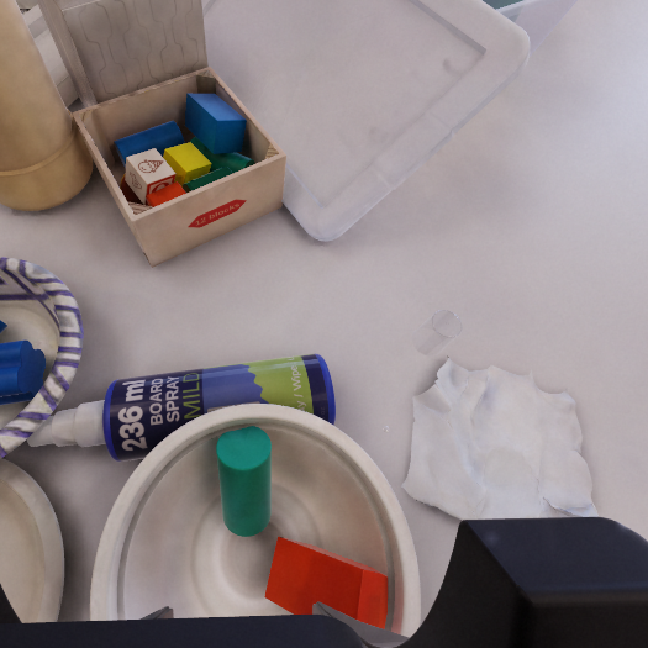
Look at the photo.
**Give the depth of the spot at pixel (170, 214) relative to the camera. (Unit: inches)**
10

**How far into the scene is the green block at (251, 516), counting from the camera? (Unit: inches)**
9

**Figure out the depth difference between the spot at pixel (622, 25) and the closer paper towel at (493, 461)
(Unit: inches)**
11

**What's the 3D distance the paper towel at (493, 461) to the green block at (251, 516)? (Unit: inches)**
7

